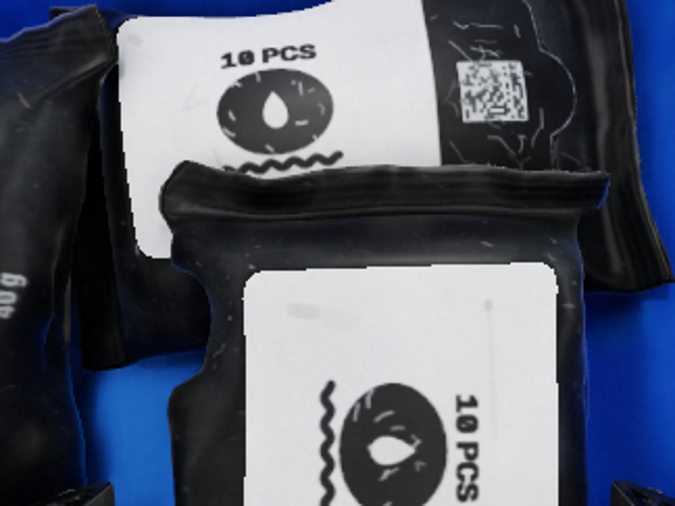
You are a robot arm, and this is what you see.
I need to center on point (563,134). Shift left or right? right
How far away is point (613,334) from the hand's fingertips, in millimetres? 67
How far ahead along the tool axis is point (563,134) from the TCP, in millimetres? 11
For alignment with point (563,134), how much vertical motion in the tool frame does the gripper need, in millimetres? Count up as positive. 79
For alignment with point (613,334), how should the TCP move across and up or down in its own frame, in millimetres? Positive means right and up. 56, 35
